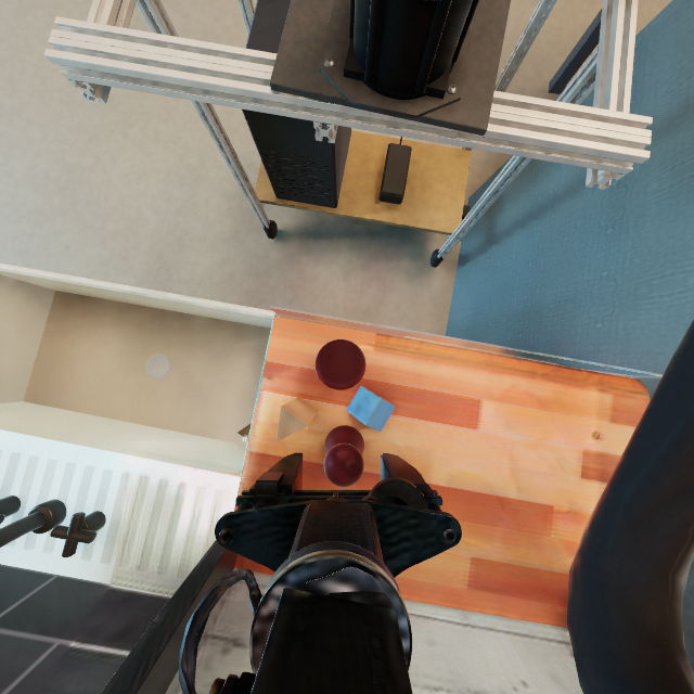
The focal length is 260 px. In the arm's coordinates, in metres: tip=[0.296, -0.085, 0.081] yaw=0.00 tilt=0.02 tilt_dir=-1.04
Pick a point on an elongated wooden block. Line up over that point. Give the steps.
Elongated wooden block: at (303, 415)
Where the gripper would land: (342, 463)
Error right in the image ≈ -0.031 m
Error up in the image ≈ 0.032 m
Image right, in the arm's axes = (cos(yaw), sin(yaw)) = (cos(0.00), sin(0.00)) = (1.000, 0.000)
Image up, in the arm's axes = (-sin(yaw), cos(yaw)) = (0.000, 1.000)
Move = error right × image right + error up × image up = -0.031 × (1.000, 0.000) + 0.032 × (0.000, 1.000) = (-0.031, 0.032) m
Target = tip + move = (0.296, -0.085) + (-0.031, 0.032) = (0.265, -0.053) m
Distance to move = √((-0.031)² + 0.032²) = 0.045 m
Already lined up (within 0.02 m)? 0.045 ≥ 0.02, so no
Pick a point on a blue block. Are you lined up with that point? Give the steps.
Blue block: at (361, 406)
Where the gripper would land: (342, 463)
Error right in the image ≈ 0.019 m
Error up in the image ≈ 0.033 m
Image right, in the arm's axes = (cos(yaw), sin(yaw)) = (cos(0.00), sin(0.00)) = (1.000, 0.000)
Image up, in the arm's axes = (-sin(yaw), cos(yaw)) = (0.000, 1.000)
Move = error right × image right + error up × image up = 0.019 × (1.000, 0.000) + 0.033 × (0.000, 1.000) = (0.019, 0.033) m
Target = tip + move = (0.296, -0.085) + (0.019, 0.033) = (0.315, -0.052) m
Distance to move = √(0.019² + 0.033²) = 0.038 m
Lined up (within 0.02 m)? 0.038 ≥ 0.02, so no
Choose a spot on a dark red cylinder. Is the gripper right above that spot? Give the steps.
Dark red cylinder: at (348, 368)
Where the gripper would land: (342, 463)
Error right in the image ≈ 0.005 m
Error up in the image ≈ 0.069 m
Image right, in the arm's axes = (cos(yaw), sin(yaw)) = (cos(0.00), sin(0.00)) = (1.000, 0.000)
Image up, in the arm's axes = (-sin(yaw), cos(yaw)) = (0.000, 1.000)
Move = error right × image right + error up × image up = 0.005 × (1.000, 0.000) + 0.069 × (0.000, 1.000) = (0.005, 0.069) m
Target = tip + move = (0.296, -0.085) + (0.005, 0.069) = (0.301, -0.016) m
Distance to move = √(0.005² + 0.069²) = 0.069 m
Lined up (within 0.02 m)? 0.069 ≥ 0.02, so no
